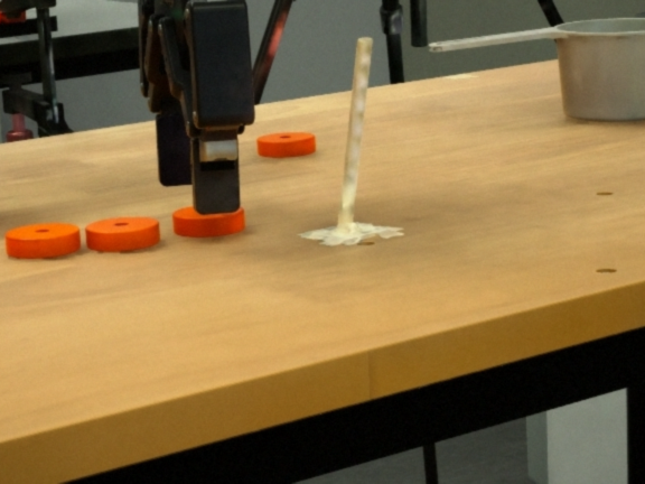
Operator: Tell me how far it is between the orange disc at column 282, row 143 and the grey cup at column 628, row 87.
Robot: 9.2 inches
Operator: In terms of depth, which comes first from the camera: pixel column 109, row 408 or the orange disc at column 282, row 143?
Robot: Pixel column 109, row 408
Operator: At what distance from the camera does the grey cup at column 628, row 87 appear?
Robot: 48.1 inches
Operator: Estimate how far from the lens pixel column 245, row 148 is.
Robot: 47.7 inches
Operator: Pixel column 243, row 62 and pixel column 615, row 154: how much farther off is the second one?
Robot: 9.7 inches
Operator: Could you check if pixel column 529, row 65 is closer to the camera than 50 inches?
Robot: No
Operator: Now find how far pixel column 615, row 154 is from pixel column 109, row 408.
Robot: 20.8 inches
